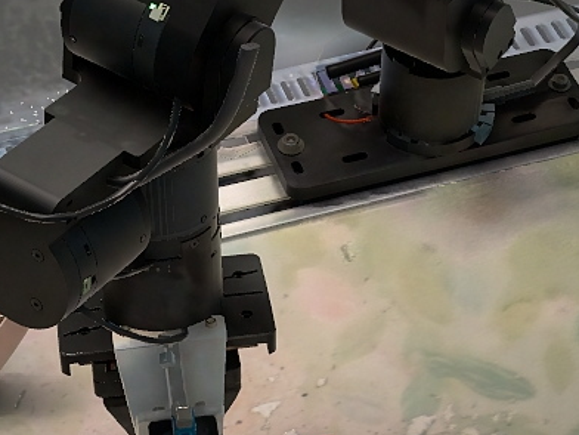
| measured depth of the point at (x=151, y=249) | 32.5 inches. |
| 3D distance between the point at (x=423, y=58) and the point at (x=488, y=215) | 4.5 inches. |
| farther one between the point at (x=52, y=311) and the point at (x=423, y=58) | The point at (x=423, y=58). |
